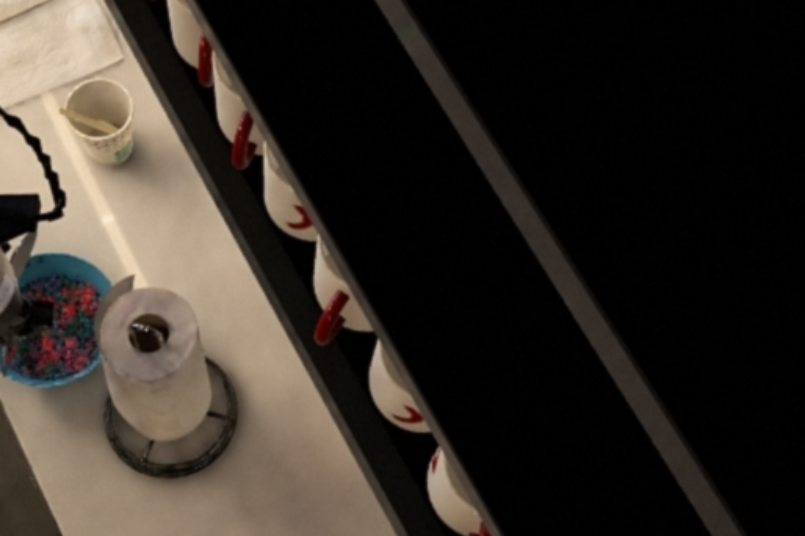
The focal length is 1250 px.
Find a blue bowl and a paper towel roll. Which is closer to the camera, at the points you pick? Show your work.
Blue bowl: pixel (102, 284), depth ~ 161.6 cm
Paper towel roll: pixel (160, 384), depth ~ 131.7 cm
Comparison: 131.7 < 161.6
Closer: paper towel roll
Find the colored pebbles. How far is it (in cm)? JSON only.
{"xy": [49, 336], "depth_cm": 160.2}
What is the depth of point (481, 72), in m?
0.434
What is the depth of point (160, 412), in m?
1.420
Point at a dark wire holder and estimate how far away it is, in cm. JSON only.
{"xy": [220, 444], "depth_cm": 158.1}
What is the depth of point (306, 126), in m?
0.747
